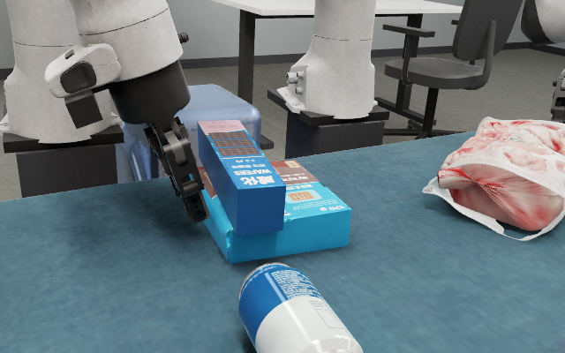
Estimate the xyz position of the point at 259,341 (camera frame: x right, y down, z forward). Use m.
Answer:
(-0.016, 0.119, 0.399)

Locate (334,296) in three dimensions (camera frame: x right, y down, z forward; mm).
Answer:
(49, 113, 521)

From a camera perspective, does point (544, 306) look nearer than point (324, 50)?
Yes

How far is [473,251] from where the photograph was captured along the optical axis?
2.015 feet

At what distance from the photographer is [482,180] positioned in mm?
664

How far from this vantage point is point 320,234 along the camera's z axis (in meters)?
0.588

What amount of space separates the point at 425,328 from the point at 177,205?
334 millimetres

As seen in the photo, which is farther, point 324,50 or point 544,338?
point 324,50

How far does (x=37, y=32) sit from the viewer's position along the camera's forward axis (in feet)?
2.539

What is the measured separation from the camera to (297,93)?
3.477 ft

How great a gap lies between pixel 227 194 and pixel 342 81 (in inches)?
20.37

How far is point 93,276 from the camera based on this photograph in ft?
1.738

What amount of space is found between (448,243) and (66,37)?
0.588 metres

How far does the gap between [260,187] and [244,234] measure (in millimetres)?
49

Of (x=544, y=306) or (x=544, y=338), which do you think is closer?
(x=544, y=338)

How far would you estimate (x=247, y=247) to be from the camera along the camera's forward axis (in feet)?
1.836

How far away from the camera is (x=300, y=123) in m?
1.076
